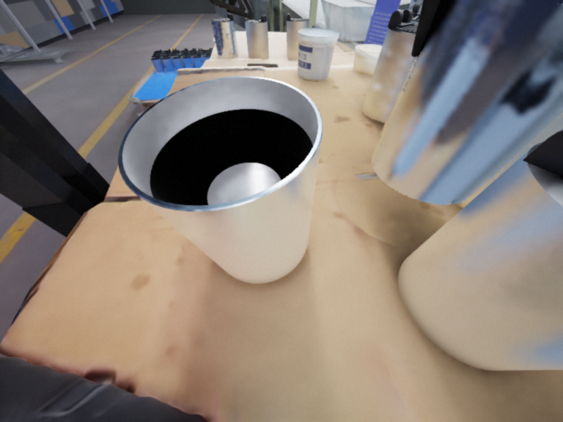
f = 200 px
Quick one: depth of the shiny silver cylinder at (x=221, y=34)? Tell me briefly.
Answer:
About 74 cm from the camera.
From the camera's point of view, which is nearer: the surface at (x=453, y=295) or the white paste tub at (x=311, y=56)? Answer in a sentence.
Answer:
The surface at (x=453, y=295) is closer.
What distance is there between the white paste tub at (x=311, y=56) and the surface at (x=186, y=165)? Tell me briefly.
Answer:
Roughly 42 cm in a straight line.
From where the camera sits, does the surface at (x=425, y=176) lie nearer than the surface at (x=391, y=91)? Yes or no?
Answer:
Yes.
